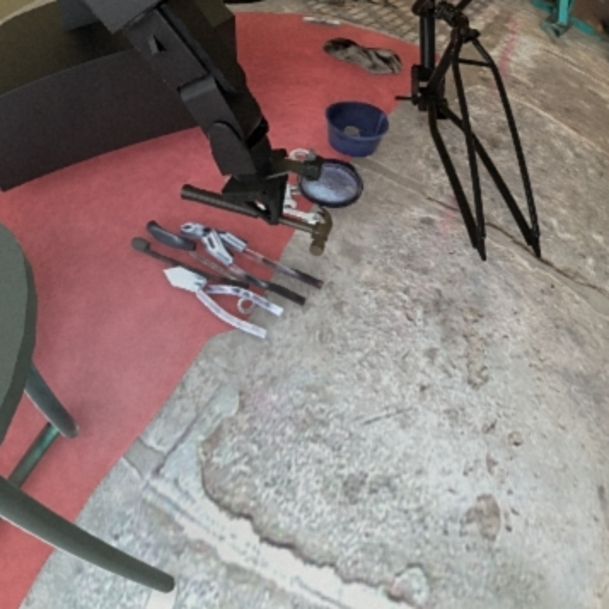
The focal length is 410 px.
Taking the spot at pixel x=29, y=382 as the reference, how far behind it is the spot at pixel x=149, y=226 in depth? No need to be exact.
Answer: 28 cm
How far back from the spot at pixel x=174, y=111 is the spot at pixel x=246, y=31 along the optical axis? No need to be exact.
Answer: 41 cm
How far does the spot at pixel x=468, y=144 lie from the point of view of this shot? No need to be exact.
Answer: 67 cm
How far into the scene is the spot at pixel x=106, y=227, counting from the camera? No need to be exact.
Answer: 68 cm
